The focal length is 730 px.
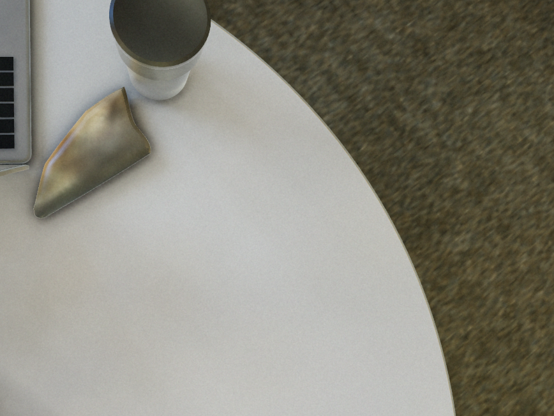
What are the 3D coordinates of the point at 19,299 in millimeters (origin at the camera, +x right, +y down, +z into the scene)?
(-285, 101, 812)

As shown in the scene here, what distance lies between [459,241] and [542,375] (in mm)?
369

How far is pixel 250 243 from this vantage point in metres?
0.858

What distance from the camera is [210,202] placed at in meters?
0.852

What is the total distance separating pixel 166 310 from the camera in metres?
0.838

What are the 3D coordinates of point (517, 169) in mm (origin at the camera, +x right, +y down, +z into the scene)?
(561, -89, 1696)

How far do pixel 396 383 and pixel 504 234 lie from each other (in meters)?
0.903

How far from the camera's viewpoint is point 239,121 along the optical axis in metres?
0.862

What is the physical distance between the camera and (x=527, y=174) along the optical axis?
1.700 meters

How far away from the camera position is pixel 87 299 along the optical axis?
82.4 cm

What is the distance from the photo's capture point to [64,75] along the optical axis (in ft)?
2.724

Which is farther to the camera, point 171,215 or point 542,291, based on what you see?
point 542,291

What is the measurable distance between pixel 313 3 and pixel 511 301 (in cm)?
81.6

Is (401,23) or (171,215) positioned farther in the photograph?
(401,23)

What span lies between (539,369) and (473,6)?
85.7cm

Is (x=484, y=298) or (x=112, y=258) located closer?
(x=112, y=258)

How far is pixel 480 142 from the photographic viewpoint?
1682 millimetres

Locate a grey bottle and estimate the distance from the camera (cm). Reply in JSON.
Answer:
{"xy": [166, 52], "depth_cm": 63.7}

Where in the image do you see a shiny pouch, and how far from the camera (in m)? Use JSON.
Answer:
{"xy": [117, 133], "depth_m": 0.814}
